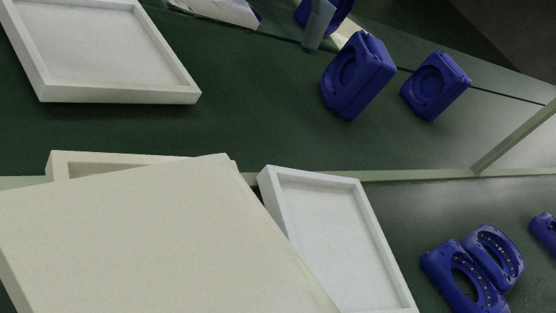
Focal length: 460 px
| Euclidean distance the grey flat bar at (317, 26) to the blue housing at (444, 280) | 93 cm |
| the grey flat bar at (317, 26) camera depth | 159 cm |
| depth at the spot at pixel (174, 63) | 104 cm |
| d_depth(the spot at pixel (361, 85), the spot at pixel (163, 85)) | 39 cm |
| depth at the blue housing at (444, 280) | 109 cm |
